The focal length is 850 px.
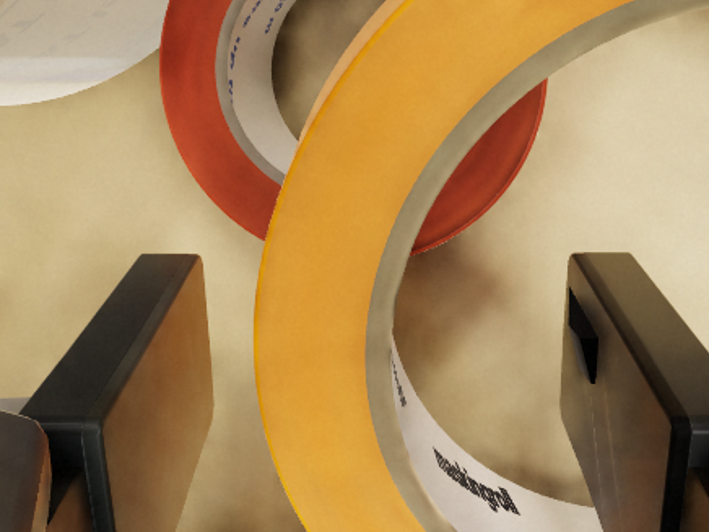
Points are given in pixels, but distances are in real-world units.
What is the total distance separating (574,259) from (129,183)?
81 mm

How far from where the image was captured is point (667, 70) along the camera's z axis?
122 millimetres

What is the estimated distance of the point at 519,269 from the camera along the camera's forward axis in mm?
133

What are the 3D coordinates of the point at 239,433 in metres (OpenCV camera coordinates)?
(-0.020, 0.029, 0.150)

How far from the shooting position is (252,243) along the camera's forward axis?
14.2cm

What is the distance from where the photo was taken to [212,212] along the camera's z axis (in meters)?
0.142

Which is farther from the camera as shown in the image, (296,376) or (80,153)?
(80,153)

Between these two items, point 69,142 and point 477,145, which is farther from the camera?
point 69,142

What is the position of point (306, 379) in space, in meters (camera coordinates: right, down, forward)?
(-0.005, 0.012, 0.094)

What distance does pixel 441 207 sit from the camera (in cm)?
11.3

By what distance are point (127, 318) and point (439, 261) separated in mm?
66

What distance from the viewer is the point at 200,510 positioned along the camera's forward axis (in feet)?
0.509

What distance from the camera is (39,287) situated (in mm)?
152

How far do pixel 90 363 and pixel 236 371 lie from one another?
0.077 metres

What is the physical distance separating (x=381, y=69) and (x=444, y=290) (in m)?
0.060

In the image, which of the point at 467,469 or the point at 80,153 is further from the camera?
the point at 80,153

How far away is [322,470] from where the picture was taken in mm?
98

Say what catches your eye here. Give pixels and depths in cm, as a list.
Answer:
- small red tape roll (208,54): 11.5 cm
- orange tape (417,490): 9.9 cm
